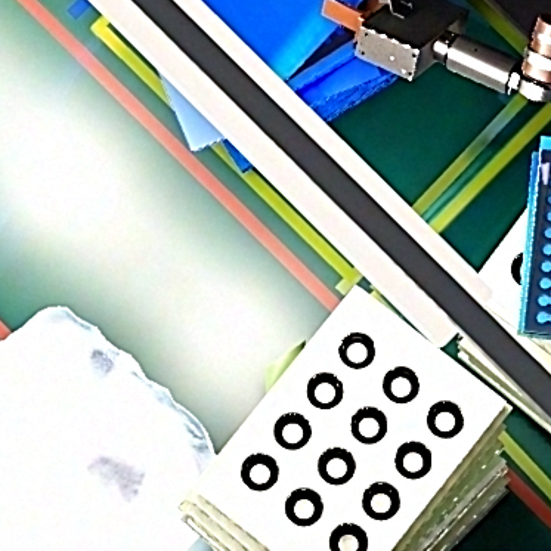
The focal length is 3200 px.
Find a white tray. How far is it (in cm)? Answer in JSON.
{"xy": [408, 408], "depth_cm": 397.1}
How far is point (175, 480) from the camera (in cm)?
410.4
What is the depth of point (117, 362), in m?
4.176
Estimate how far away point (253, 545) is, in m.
3.938
